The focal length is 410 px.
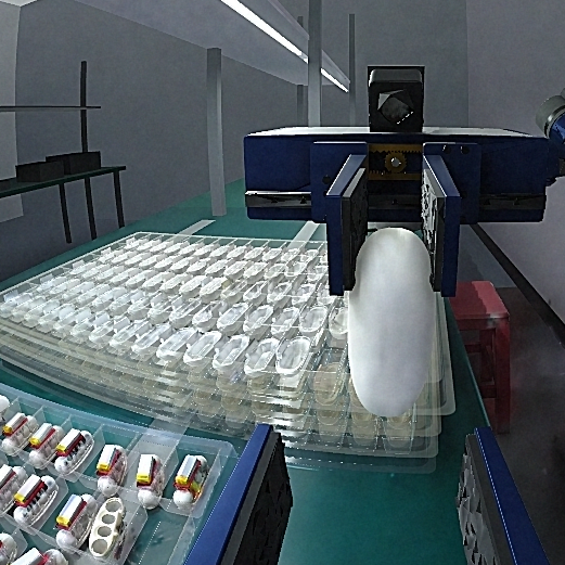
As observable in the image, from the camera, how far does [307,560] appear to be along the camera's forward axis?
259 millimetres

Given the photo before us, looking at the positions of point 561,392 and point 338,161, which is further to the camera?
point 561,392

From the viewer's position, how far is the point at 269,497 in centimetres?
8.1

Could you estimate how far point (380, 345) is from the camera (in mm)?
103

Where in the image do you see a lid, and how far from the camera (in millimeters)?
[383,379], 107 millimeters

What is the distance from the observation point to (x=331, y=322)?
41.6 centimetres

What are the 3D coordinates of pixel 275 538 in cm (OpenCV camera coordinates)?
(-0.5, 5.8, 8.2)

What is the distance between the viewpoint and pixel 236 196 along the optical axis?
5.578ft

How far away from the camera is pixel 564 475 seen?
0.973 metres

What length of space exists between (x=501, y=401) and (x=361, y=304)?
134.0 cm

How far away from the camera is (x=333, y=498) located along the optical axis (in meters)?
0.312

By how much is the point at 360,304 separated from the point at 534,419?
1.508 meters

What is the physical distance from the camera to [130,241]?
2.492 feet

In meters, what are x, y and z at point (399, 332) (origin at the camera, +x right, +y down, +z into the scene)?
(0.029, 0.013, 0.101)

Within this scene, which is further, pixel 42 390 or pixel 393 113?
pixel 42 390

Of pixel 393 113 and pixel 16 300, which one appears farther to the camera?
pixel 16 300

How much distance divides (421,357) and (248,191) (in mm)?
134

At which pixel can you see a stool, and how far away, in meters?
[490,319], 1.121 meters
